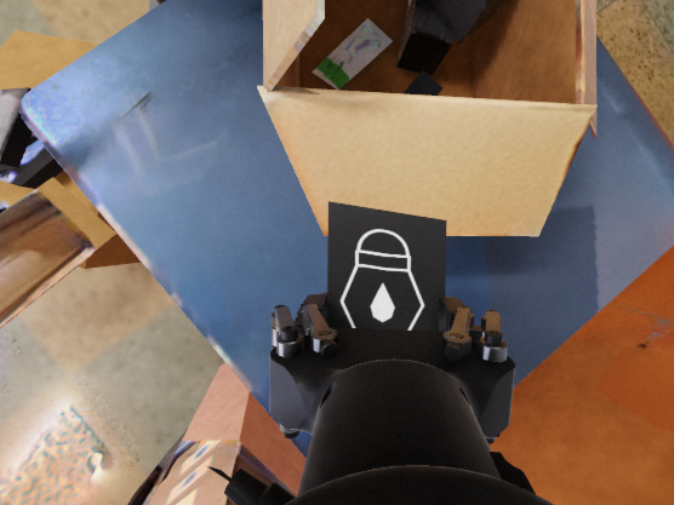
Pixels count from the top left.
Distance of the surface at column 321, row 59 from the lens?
22.6 inches.
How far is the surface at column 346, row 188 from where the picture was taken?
13.0 inches.
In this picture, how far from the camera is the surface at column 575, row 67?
12.7 inches.
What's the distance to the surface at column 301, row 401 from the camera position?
4.3 inches.
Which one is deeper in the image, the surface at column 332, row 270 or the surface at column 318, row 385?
The surface at column 332, row 270.
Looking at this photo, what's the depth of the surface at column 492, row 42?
19.5 inches.
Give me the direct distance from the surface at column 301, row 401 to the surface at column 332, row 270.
3.8 inches.
